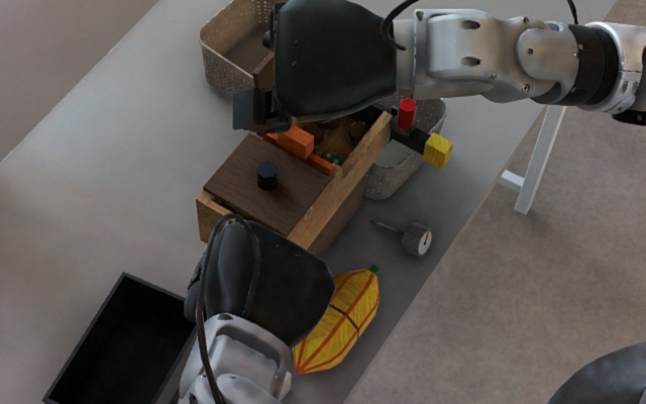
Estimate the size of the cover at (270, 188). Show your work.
Physical size ≈ 8.1 cm
Endpoints: (224, 162), (308, 209)
Apparent size = √((308 − 224)² + (209 − 162)²) = 96 px
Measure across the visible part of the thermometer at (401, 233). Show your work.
Physical size ≈ 6.1 cm
Endpoints: (370, 221), (430, 245)
Apparent size = √((430 − 370)² + (245 − 221)²) = 65 px
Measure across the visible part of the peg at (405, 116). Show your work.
Physical size ≈ 2.8 cm
Endpoints: (403, 129), (409, 98)
Apparent size = √((409 − 403)² + (129 − 98)²) = 32 px
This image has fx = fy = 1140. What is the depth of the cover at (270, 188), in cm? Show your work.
Distance = focal length × physical size / apparent size = 1140 × 8.1 / 96 = 96.2 cm
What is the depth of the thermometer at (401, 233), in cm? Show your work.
Distance = focal length × physical size / apparent size = 1140 × 6.1 / 65 = 107.0 cm
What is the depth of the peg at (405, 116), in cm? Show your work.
Distance = focal length × physical size / apparent size = 1140 × 2.8 / 32 = 99.8 cm
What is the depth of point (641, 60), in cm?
82.4
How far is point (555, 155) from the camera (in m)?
2.018
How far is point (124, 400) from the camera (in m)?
0.947
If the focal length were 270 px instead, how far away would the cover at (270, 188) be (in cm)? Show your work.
Distance = focal length × physical size / apparent size = 270 × 8.1 / 96 = 22.8 cm
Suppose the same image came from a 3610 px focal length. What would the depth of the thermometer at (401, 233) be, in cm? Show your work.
Distance = focal length × physical size / apparent size = 3610 × 6.1 / 65 = 338.8 cm
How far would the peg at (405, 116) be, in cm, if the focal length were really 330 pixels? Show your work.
Distance = focal length × physical size / apparent size = 330 × 2.8 / 32 = 28.9 cm
